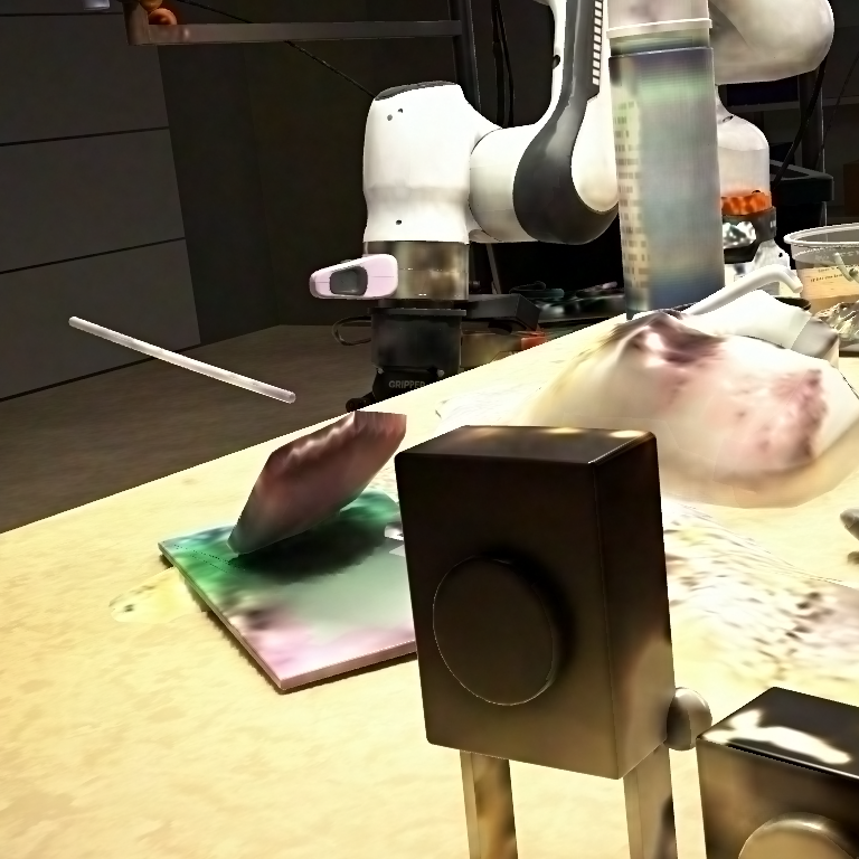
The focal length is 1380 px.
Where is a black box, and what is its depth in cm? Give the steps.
Position in the image: (569, 590)
Endpoints: (417, 660), (671, 630)
Size in pixels = √((671 - 417)² + (660 - 630)²) = 256 px
True size ≈ 4.6 cm
Distance = focal length · true size / size in pixels = 1380 · 4.6 / 256 = 24.8 cm
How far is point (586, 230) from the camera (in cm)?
111.5
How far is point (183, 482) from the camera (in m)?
0.677
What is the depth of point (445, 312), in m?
1.121
